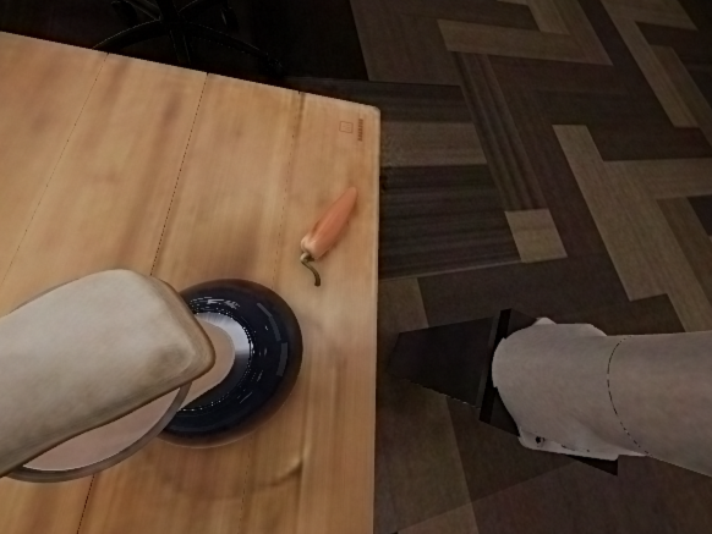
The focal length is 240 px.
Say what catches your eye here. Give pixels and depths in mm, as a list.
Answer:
- office chair (171, 28): 945 mm

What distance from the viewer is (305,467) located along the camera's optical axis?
28.7cm

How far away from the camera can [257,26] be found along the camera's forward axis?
1229 millimetres

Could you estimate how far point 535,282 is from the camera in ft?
3.290

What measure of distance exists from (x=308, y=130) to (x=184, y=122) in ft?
0.627

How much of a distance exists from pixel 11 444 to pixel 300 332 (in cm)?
23.3

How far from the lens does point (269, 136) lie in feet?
1.404

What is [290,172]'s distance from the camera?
41.1cm

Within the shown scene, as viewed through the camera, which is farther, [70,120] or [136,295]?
[70,120]

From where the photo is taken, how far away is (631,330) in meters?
0.994

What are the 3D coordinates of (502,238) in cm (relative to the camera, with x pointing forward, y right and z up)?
(104.9, 65.2, 11.7)

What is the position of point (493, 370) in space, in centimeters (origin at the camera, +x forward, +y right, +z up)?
(33.2, 19.9, -15.1)

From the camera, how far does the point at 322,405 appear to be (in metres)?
0.310

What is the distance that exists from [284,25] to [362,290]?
1.530 meters

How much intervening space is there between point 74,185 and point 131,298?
1.228ft

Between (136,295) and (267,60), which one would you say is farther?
(267,60)

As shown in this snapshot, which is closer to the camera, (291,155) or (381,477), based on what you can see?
(291,155)

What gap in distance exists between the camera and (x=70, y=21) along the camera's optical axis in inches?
42.73
